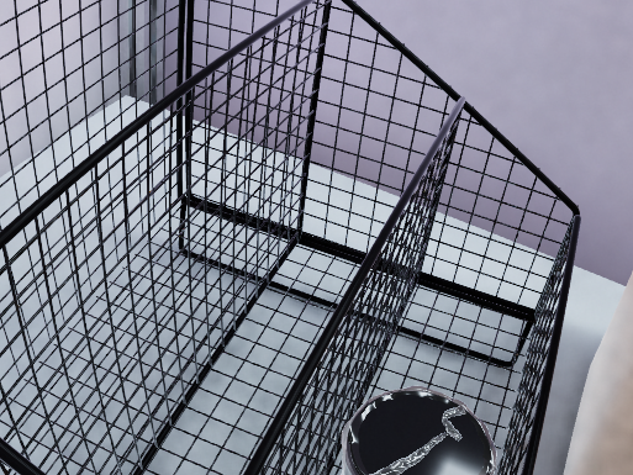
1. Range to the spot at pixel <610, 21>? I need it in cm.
42.6 centimeters
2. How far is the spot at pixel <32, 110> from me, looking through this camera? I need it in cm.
53.5 centimeters
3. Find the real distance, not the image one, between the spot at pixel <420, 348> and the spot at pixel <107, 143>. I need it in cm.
26.1 centimeters
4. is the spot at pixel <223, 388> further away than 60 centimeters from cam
Nope
